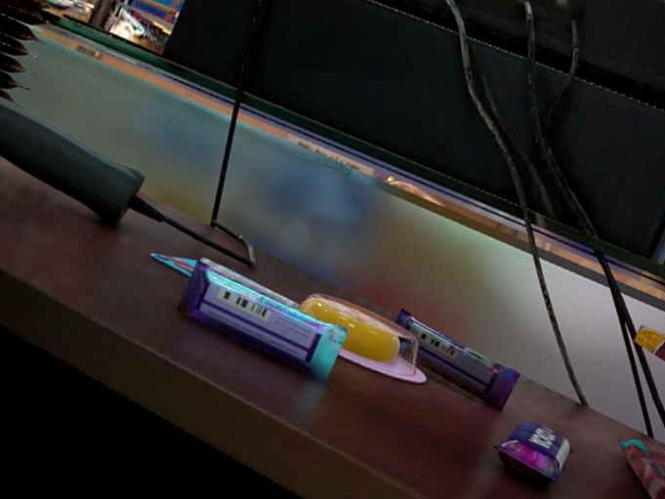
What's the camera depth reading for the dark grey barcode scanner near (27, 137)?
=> Depth: 581 mm.
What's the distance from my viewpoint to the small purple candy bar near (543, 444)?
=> That's 428 mm.
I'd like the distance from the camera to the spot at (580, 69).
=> It's 793 mm away.
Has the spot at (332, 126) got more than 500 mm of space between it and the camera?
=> Yes.
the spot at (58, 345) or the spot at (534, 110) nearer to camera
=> Closer: the spot at (58, 345)
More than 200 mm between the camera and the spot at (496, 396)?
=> Yes.
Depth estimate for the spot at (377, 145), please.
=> About 772 mm from the camera.
